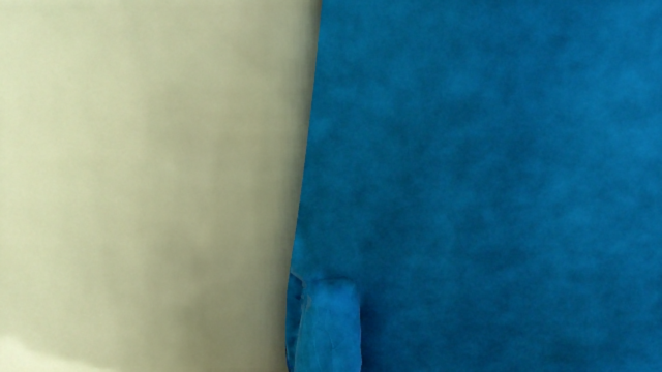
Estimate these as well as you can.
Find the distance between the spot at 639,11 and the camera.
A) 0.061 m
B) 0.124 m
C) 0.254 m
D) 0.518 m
A
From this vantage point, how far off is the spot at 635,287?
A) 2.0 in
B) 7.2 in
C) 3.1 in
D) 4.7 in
C
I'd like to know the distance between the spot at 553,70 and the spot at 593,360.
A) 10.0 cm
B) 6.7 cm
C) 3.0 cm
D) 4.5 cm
D
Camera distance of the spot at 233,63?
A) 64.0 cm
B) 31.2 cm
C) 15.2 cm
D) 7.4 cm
D
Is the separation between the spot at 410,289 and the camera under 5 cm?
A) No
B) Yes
A
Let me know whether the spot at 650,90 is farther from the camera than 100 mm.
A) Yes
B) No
B
